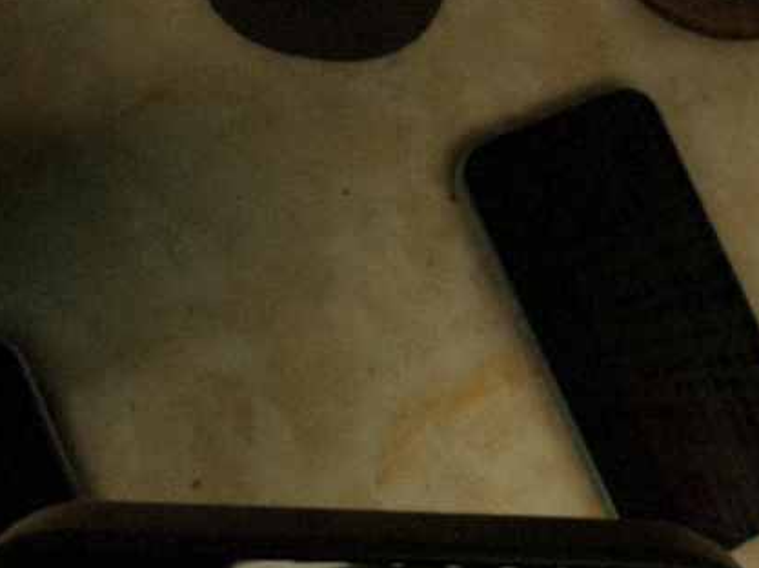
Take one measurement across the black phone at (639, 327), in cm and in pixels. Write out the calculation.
Actual size: about 14.7 cm
Opposite edges: (540, 116), (742, 547)
Size in the image = sqrt((742 - 540)^2 + (547 - 116)^2) = 476 px
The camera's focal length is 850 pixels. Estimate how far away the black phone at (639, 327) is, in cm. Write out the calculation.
Depth = focal length * actual size / size in the image = 850 * 14.7 / 476 = 26.2 cm
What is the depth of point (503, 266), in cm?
25.9
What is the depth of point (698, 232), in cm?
27.0
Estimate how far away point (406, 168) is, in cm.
27.1
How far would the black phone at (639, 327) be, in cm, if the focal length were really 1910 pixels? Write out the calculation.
Depth = focal length * actual size / size in the image = 1910 * 14.7 / 476 = 59.0 cm
